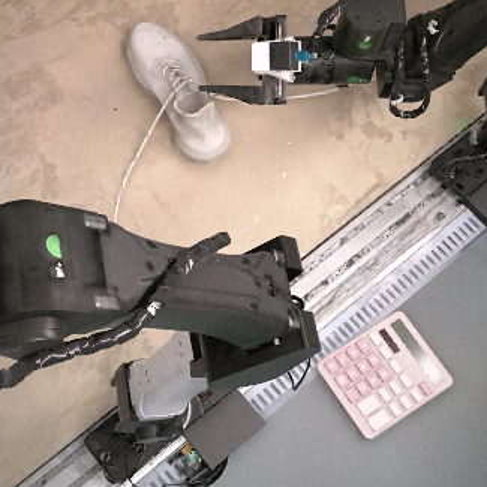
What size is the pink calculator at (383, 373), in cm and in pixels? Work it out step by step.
Physical size ≈ 14.4 cm
Endpoints: (339, 404), (427, 344)
Size in pixels = √((427 - 339)² + (404 - 344)²) = 107 px
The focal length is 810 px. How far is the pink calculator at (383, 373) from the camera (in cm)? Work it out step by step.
Depth = focal length · physical size / size in pixels = 810 · 14.4 / 107 = 109.0 cm
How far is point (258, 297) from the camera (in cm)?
57.8
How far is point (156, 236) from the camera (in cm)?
112.3
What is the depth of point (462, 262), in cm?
112.1
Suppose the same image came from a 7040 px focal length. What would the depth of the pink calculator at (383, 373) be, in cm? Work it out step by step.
Depth = focal length · physical size / size in pixels = 7040 · 14.4 / 107 = 947.4 cm
